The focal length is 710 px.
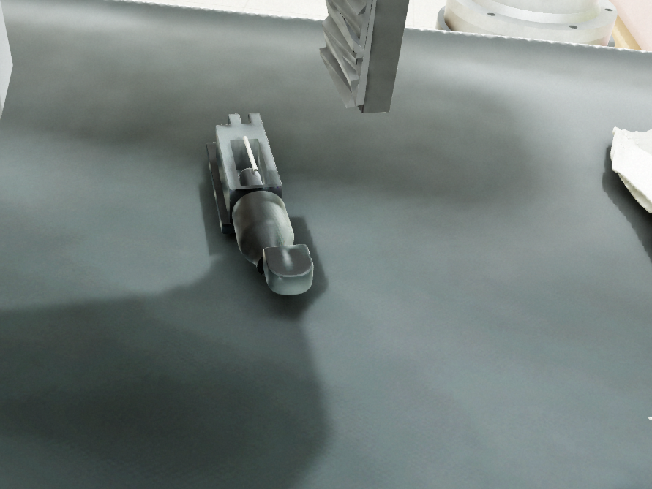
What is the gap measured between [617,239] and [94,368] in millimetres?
139

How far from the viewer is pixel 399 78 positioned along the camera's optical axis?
0.875ft

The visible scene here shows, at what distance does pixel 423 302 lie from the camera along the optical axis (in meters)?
0.17

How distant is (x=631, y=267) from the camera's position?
18.6cm

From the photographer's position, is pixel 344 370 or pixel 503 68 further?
pixel 503 68

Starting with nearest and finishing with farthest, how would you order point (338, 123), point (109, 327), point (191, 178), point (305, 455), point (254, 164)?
point (305, 455), point (109, 327), point (254, 164), point (191, 178), point (338, 123)

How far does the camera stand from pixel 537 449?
0.14 metres

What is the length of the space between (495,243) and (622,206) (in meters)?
0.05

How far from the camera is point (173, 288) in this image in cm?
16.6

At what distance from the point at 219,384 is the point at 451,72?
0.576 ft

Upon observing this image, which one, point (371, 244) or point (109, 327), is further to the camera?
point (371, 244)

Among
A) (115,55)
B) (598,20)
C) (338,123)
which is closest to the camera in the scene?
(338,123)

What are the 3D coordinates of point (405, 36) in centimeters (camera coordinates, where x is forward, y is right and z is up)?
(30.0, 3.4, 8.8)

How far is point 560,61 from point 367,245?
0.16 meters

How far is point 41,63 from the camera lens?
255 millimetres

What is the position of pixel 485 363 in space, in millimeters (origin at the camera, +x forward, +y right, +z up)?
(155, 35, -26)

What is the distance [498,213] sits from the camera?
20.1 centimetres

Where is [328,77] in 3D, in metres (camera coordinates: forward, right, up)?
(0.263, 0.001, 0.062)

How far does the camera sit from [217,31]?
0.29 metres

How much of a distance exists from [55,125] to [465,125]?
0.13 metres

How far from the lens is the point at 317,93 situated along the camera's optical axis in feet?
0.83

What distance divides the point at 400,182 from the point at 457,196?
1.7 centimetres

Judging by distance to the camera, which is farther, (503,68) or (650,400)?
(503,68)
